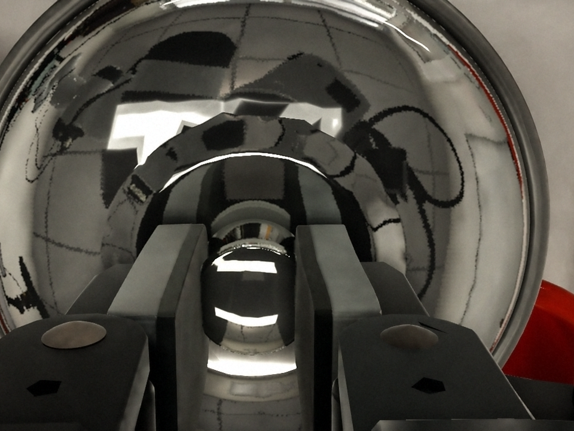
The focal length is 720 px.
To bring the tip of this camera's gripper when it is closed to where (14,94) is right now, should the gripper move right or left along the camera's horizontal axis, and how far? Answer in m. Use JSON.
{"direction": "left", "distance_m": 0.035}

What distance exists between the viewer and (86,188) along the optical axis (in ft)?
0.337

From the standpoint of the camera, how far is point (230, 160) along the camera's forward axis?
0.100m

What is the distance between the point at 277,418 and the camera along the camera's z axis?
0.115m

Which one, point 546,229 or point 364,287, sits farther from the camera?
point 546,229

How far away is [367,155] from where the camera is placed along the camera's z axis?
0.102 meters

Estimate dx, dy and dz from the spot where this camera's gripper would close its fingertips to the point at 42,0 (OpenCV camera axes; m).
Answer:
(-0.063, -0.071, 0.093)

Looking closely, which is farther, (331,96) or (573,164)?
(573,164)

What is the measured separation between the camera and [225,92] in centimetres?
9.9

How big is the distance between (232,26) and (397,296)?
0.043 metres

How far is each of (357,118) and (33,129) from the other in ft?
0.153

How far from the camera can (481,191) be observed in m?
0.107

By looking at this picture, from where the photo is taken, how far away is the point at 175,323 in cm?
6.7

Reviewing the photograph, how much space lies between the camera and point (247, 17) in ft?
0.322

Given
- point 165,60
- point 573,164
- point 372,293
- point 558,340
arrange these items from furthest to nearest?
point 573,164 → point 558,340 → point 165,60 → point 372,293

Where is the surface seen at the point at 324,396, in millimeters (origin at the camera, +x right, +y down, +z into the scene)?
(4, 18, 70)

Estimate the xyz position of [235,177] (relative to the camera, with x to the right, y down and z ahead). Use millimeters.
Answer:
(-7, -5, 101)

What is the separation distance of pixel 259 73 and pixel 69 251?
39 mm

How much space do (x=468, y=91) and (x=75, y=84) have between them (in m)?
0.056

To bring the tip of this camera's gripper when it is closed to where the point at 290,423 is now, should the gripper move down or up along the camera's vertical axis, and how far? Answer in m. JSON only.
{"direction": "down", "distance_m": 0.023}

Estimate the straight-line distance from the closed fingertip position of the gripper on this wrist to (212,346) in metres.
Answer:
0.012

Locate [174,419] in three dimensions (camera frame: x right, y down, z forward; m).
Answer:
(-0.011, 0.020, 0.070)

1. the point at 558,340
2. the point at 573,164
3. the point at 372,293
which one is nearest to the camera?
the point at 372,293

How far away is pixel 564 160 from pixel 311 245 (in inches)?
5.99

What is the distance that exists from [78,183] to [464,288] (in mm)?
60

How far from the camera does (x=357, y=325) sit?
0.063 m

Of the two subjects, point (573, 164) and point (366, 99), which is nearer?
point (366, 99)
